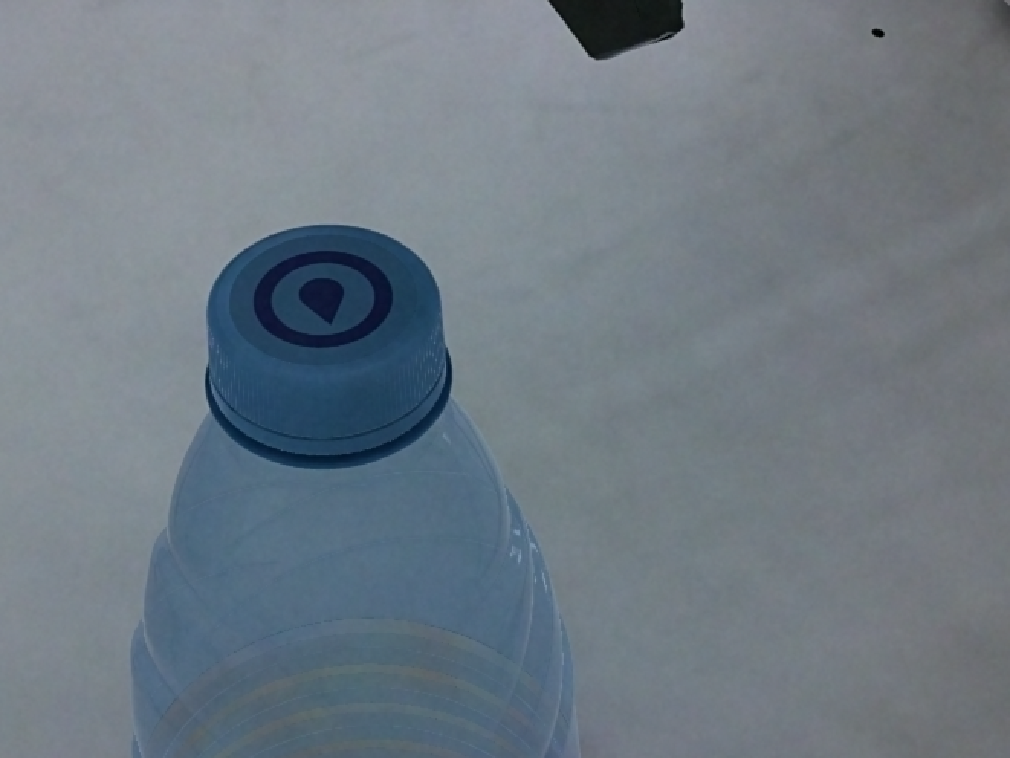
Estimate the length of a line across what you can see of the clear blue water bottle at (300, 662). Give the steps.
True span ≈ 6.2 cm
Opposite edges: (129, 662), (572, 662)
Span in the image = 572 - 129 = 443 px
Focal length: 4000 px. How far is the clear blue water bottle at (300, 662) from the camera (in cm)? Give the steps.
Distance from the camera = focal length · true span / span in the image = 4000 · 6.2 / 443 = 56.0 cm
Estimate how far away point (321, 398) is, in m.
0.512
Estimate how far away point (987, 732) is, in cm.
67.9
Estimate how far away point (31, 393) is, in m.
0.739
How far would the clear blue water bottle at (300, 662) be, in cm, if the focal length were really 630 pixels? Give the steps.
Distance from the camera = focal length · true span / span in the image = 630 · 6.2 / 443 = 8.8 cm
